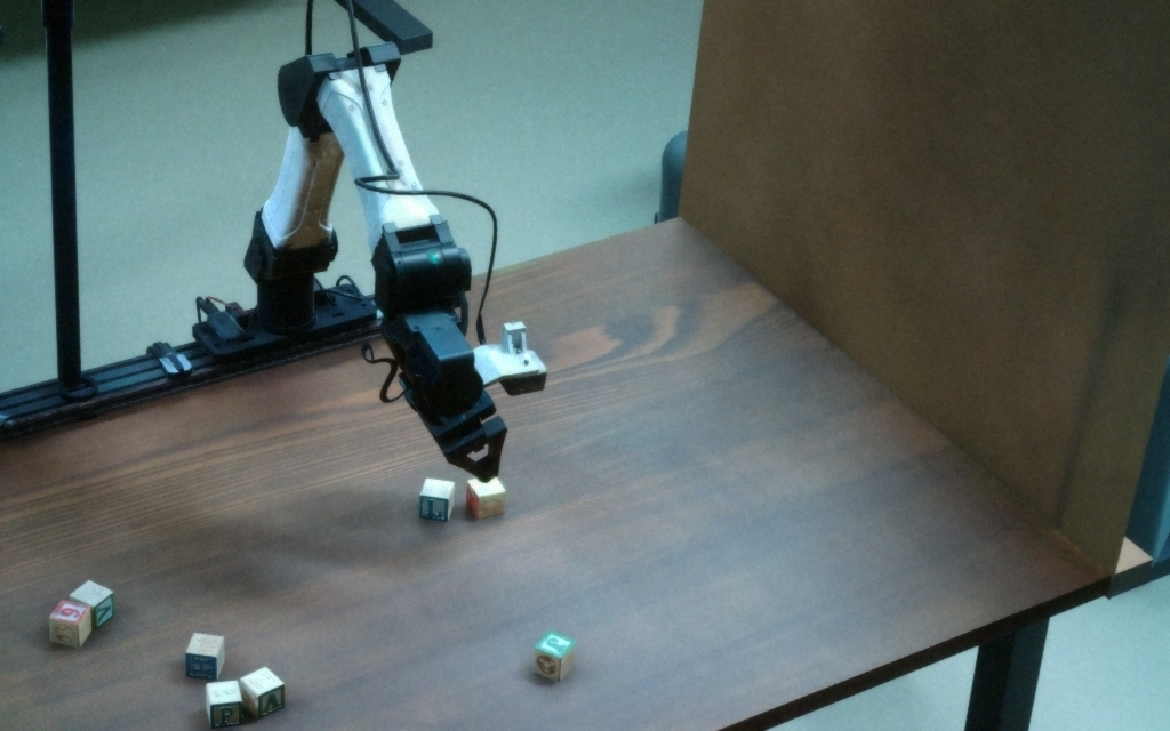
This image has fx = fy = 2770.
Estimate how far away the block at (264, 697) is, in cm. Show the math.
Actual size ≈ 4.1 cm
Edge pixels: (253, 672), (272, 713)
Apparent size = √((272 - 253)² + (713 - 672)²) = 45 px
Distance = focal length × actual size / apparent size = 2770 × 4.1 / 45 = 252.4 cm
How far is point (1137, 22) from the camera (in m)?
2.598
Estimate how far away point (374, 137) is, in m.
2.650
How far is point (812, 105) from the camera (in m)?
3.075
